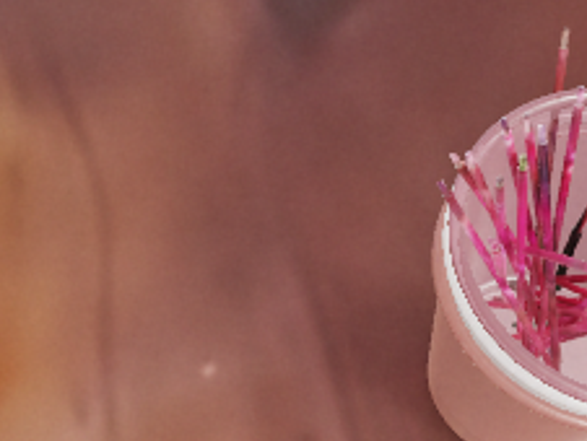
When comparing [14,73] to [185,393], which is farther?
[14,73]

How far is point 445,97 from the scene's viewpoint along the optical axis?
30.9 centimetres

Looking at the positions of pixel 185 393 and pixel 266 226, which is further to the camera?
pixel 266 226

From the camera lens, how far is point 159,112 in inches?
11.80

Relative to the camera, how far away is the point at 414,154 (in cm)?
30.0

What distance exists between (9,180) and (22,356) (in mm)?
51

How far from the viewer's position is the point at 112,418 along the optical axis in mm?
258

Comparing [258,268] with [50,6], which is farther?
[50,6]

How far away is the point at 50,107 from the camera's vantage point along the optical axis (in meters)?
0.298

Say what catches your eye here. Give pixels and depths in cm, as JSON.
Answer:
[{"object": "pink wires", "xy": [557, 330], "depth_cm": 23.1}]

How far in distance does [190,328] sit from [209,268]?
0.017m

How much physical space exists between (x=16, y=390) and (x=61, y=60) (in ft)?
0.324

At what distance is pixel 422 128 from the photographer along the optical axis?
30.4cm

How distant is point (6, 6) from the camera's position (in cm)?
31.3

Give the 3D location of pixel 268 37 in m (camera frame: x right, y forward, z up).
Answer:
(-0.007, 0.314, 0.052)

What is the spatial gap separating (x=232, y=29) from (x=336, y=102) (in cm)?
3.8

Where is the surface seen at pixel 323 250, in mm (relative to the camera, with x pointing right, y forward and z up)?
(8, 284, -8)

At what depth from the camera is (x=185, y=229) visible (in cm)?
28.3
